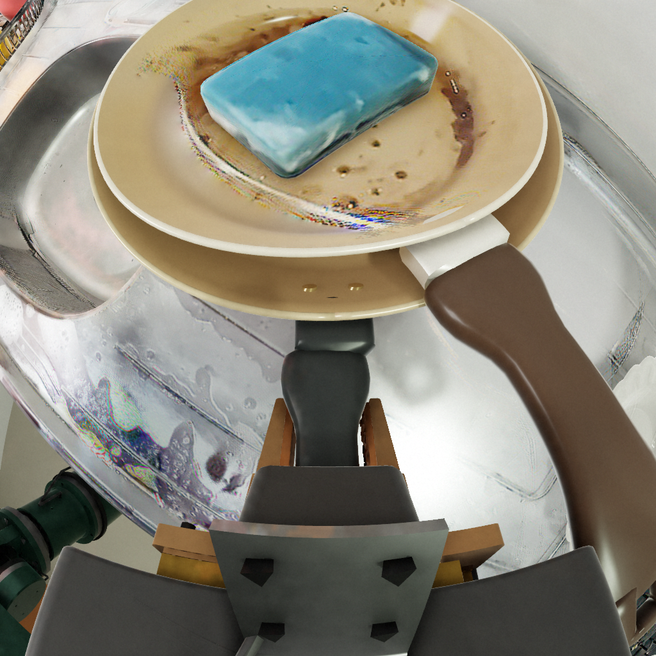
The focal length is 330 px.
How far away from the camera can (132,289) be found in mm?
227

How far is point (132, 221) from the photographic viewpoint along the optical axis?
122 millimetres

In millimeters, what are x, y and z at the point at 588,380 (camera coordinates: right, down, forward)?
(76, 15, 74)

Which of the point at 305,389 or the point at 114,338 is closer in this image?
the point at 305,389

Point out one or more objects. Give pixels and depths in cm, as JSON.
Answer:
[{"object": "blue sponge", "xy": [278, 109], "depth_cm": 11.7}]

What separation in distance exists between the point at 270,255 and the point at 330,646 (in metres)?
0.099

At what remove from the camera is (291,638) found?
1.34 inches

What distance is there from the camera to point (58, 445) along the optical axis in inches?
8.40

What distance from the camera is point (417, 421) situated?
0.224 m

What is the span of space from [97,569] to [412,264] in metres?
0.127

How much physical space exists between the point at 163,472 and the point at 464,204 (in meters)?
0.267

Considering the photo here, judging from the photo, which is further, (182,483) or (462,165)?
(182,483)

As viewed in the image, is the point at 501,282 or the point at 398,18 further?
the point at 398,18

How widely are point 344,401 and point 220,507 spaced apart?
18.7 cm

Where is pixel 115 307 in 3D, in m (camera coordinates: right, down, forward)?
(-0.171, -0.016, 0.226)

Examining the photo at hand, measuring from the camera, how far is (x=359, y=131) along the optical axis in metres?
0.138

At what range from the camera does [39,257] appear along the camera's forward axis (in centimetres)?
32.2

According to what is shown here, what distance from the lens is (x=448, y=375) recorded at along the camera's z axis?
226 mm
